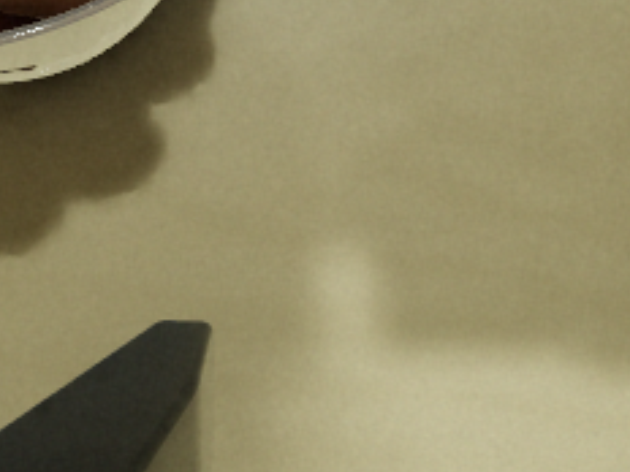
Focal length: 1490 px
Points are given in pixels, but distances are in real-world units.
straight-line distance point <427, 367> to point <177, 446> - 117 millimeters
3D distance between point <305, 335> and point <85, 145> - 40 millimeters
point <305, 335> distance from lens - 203 millimeters
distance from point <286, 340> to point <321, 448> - 15 millimeters
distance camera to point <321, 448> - 201 millimeters
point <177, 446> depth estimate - 89 millimeters
